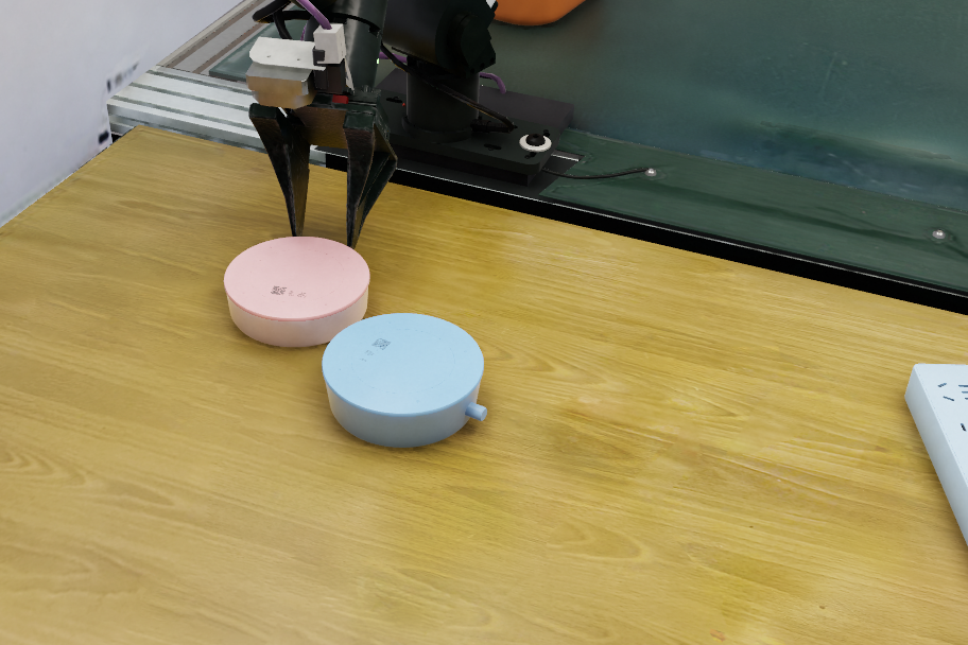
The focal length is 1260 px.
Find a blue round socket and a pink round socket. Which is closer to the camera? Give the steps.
Blue round socket: pixel (386, 399), depth ≈ 78.7 cm
Pink round socket: pixel (318, 275), depth ≈ 90.3 cm
Compare the depths: 78.7 < 90.3
Answer: blue round socket
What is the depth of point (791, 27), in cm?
135.4
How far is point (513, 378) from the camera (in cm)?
86.2
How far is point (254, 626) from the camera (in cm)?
68.3
